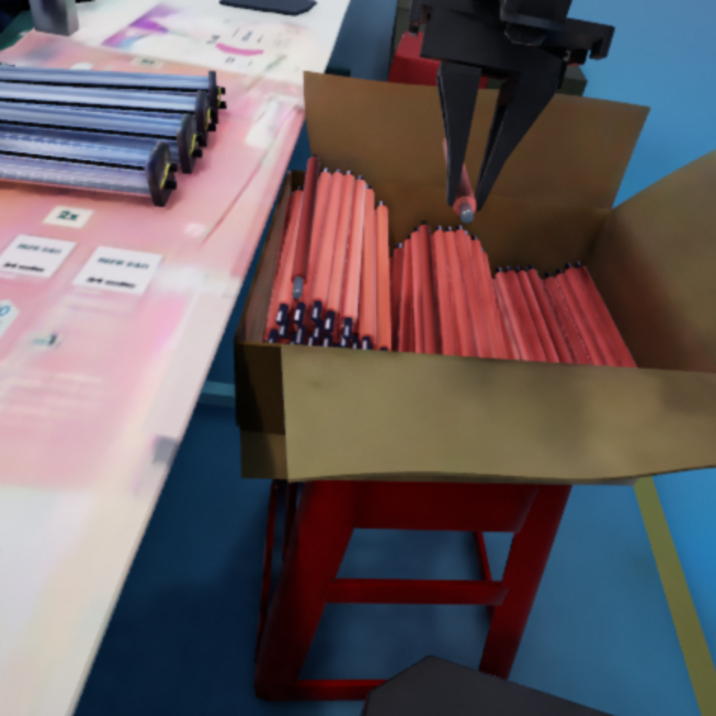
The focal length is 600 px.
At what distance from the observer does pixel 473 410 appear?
436mm

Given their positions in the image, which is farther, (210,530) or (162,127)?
(210,530)

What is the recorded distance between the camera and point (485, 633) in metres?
1.02

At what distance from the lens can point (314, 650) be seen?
97.4 centimetres

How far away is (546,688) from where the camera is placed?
97.4cm

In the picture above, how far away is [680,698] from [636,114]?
36.40 inches

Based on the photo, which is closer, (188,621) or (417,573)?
(188,621)

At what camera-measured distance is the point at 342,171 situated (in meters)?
0.68

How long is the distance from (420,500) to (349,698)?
472 mm

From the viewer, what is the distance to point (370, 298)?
53.3cm

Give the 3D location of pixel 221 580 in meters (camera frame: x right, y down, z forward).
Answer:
(-0.235, 0.383, 1.037)

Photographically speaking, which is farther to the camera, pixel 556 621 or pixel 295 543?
pixel 556 621

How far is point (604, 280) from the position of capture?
72.8 centimetres

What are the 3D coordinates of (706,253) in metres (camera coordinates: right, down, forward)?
(0.360, -0.109, 0.608)

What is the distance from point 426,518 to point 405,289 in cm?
25.2

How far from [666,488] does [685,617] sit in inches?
11.41

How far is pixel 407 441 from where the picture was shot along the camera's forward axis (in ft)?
1.32
